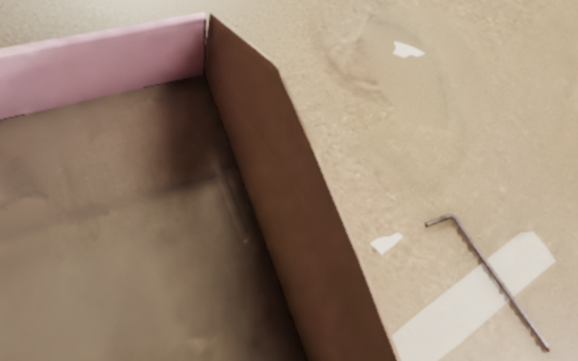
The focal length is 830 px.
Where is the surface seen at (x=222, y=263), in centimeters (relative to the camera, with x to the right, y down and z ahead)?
(-3.3, 4.1, 41.3)

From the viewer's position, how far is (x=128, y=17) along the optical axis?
47.3cm

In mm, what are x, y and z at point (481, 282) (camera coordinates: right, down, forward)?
(101, 54, 429)

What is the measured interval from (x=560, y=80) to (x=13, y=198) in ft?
1.029

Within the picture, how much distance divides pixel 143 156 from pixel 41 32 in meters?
0.095

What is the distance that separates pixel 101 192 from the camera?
0.421 meters

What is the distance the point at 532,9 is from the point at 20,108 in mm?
306

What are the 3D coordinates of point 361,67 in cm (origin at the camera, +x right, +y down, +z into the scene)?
(4.2, -6.4, 47.8)

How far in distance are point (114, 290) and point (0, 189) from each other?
3.01 inches

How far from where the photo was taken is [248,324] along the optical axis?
401mm

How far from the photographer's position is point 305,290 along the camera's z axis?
371mm

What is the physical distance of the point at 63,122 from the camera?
0.435 m

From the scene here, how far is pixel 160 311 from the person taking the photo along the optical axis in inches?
15.69

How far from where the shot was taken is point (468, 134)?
0.468 metres

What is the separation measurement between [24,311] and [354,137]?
7.55 inches

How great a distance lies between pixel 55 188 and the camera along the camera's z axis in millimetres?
419

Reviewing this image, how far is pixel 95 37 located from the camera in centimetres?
40.0
